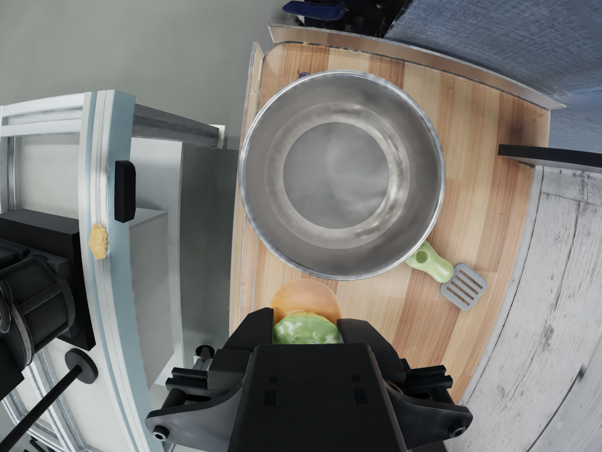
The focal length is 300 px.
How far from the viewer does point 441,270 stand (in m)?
0.22

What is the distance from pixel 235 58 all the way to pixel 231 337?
2.476 ft

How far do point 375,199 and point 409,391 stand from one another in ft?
0.48

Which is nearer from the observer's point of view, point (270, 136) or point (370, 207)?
point (270, 136)

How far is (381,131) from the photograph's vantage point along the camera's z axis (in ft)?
0.66

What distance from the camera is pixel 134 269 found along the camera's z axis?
17.95 inches

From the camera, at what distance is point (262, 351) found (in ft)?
0.21

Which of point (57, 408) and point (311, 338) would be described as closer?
point (311, 338)

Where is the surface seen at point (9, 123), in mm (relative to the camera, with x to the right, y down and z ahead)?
(-365, -128, 238)

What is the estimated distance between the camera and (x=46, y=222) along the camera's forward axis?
10.07 inches

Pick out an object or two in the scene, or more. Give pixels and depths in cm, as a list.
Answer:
- silver metal vessel (336, 210): 21.3 cm
- spatula (433, 260): 21.6 cm

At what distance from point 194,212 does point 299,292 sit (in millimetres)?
695

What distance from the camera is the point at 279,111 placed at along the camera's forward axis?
17.1cm

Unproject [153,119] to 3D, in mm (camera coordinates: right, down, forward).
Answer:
(-204, -147, 367)

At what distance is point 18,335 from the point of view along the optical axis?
158mm

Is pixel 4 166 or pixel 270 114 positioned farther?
pixel 4 166

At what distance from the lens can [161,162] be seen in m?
0.55

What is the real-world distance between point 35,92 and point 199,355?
1.06m
